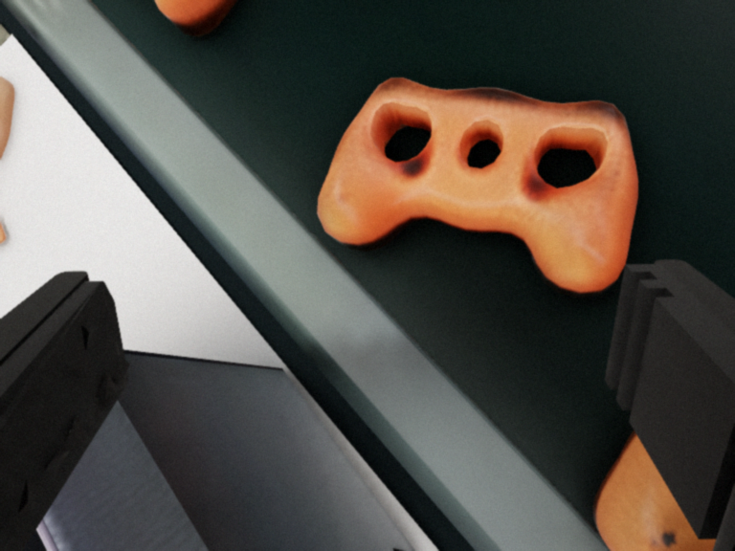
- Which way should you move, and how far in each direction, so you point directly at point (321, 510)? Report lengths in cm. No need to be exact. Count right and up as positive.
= [-2, -13]
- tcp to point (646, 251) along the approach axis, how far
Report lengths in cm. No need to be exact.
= 19
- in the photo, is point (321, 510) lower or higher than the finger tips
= Lower.
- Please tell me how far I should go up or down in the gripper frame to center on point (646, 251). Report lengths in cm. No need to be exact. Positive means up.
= -7
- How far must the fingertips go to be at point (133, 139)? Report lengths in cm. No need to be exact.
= 33
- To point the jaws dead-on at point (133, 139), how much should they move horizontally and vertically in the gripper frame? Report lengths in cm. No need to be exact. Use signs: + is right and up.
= [-14, -4]
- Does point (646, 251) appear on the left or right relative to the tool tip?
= right
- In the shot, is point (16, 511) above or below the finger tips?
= Below.
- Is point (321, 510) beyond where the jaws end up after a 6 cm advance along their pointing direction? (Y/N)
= Y.
